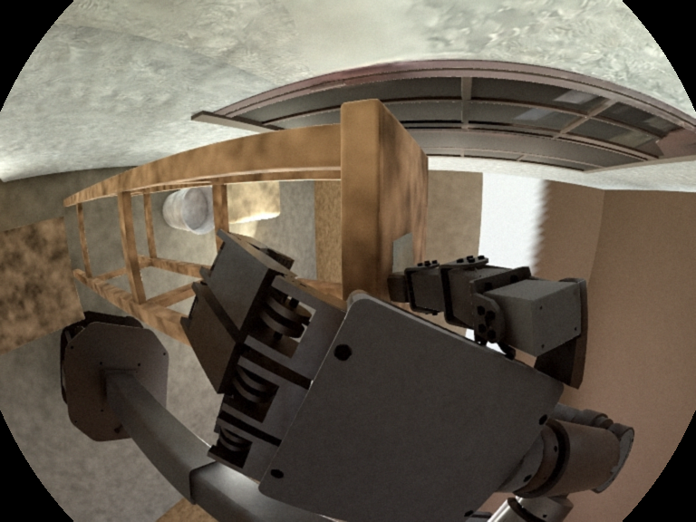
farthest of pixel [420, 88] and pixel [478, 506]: Pixel [420, 88].
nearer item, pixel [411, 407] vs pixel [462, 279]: Pixel [411, 407].
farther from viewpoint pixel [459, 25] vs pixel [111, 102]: Pixel [111, 102].
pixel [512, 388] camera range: 7.5 cm.
